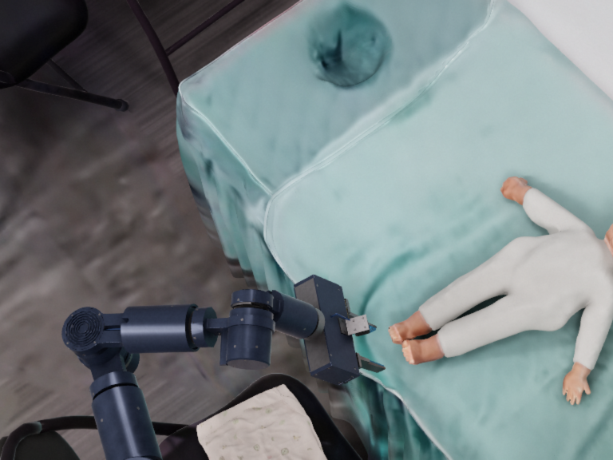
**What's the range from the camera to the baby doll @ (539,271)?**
8.9 feet

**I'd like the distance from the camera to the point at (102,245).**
12.3 feet

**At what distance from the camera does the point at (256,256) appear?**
10.6 feet

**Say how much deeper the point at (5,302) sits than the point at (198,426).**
2.3 feet

